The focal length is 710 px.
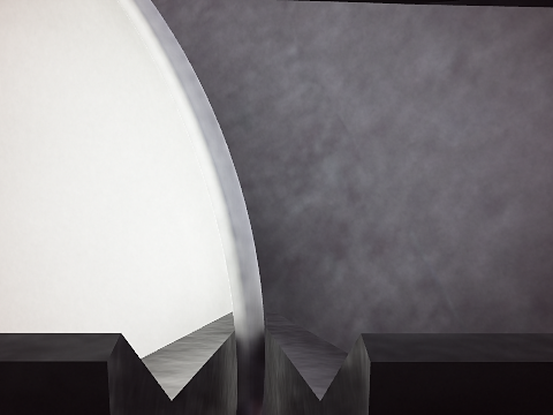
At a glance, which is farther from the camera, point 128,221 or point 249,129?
point 249,129

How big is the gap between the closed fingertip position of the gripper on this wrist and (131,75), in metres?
0.06

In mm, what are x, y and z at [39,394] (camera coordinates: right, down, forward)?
(-20, 16, 60)

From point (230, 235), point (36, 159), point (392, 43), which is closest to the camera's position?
point (230, 235)

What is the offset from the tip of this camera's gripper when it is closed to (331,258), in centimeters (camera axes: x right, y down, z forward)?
(2.1, -1.1, 7.7)

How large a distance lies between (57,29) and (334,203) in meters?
0.10

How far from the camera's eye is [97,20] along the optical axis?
151 millimetres

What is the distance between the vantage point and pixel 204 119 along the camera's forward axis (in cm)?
11.9

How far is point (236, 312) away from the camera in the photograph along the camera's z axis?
11.9cm

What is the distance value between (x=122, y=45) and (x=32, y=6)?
31 millimetres

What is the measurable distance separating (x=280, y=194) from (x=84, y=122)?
0.08 meters

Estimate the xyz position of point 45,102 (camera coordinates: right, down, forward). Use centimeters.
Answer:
(-5.5, -2.5, 16.8)

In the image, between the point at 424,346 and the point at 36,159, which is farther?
the point at 36,159

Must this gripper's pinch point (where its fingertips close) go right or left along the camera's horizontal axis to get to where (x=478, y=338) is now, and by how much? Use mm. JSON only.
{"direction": "right", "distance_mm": 23}

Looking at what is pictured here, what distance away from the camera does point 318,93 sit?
0.21 metres

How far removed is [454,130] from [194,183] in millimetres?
84

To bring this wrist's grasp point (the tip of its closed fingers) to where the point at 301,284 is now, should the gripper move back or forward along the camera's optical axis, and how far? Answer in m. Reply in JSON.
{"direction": "forward", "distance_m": 0.083}

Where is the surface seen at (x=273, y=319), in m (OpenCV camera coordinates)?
(-0.001, 0.021, 0.131)

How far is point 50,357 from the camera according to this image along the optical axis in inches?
2.35

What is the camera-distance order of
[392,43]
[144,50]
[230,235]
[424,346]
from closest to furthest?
[424,346] → [230,235] → [144,50] → [392,43]

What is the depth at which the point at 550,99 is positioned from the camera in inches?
7.20

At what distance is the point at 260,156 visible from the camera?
226 millimetres

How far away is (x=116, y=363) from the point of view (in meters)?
0.06

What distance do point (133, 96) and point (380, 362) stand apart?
108mm

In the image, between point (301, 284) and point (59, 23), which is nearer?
point (59, 23)

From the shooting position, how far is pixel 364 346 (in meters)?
0.06

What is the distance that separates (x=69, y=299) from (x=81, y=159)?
0.04 meters
